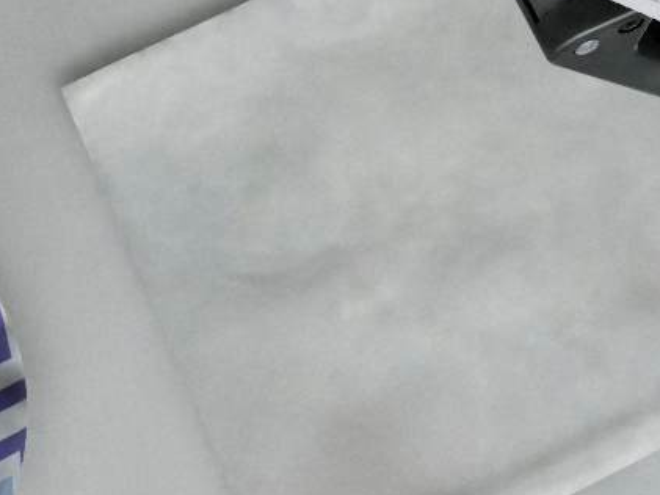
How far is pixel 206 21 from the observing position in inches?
26.31

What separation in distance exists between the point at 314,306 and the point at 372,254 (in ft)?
0.076

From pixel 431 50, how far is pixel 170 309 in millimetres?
113

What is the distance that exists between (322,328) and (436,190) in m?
0.055

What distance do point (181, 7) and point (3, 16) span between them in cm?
5.6

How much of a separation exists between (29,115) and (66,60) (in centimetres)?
2.1

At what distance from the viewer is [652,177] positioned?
0.645 metres

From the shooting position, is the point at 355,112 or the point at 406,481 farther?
the point at 355,112

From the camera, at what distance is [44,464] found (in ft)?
2.063

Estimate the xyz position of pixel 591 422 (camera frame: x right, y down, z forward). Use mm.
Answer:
(75, 50, 620)

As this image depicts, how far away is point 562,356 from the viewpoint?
62.8cm

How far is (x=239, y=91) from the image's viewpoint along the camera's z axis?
66.3cm

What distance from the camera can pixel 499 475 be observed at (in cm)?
61.6

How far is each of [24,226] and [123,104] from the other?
1.89 inches

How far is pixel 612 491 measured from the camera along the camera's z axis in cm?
61.5

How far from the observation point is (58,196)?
0.657m

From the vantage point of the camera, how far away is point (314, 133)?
2.155ft

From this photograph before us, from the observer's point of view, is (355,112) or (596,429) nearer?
(596,429)

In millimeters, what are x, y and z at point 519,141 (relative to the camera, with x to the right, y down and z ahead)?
(57, -32, 651)

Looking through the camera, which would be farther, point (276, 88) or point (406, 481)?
point (276, 88)

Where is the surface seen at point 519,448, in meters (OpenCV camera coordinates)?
(0.054, 0.057, 0.619)
